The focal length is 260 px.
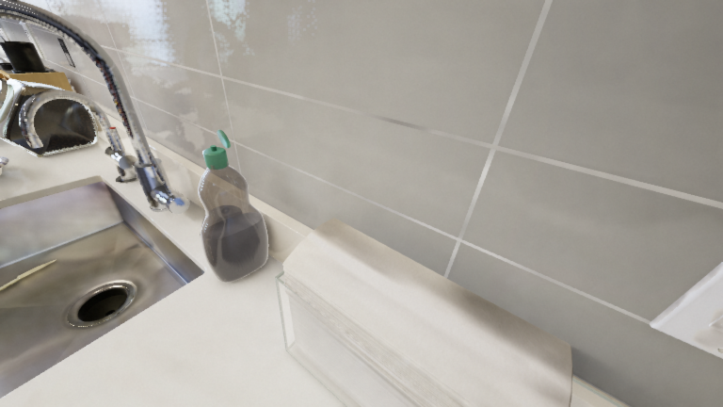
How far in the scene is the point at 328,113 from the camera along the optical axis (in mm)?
306

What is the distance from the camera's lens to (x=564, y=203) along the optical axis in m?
0.205

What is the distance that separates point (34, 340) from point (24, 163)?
0.538 m

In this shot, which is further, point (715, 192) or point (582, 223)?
point (582, 223)

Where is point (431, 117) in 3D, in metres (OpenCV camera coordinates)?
(0.064, -0.079, 0.238)

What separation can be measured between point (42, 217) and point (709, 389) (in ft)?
3.818

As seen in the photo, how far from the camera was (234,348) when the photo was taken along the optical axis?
357 mm

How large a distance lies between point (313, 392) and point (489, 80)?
38.4 centimetres

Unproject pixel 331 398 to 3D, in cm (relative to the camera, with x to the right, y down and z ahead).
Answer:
(-3.6, 23.8, 31.6)

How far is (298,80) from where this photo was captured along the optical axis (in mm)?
311

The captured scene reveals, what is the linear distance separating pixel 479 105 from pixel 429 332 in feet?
0.606

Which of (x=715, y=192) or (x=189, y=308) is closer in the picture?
(x=715, y=192)

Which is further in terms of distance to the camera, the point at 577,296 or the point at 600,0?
the point at 577,296

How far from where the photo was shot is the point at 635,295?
0.203m

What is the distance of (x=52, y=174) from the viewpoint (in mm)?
687

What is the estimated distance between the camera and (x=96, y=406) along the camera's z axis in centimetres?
29.3

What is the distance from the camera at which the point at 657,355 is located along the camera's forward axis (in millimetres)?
212

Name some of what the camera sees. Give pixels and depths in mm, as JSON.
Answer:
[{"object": "soap bottle", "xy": [231, 236], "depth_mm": 401}, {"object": "clear holder", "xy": [313, 351], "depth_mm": 299}]
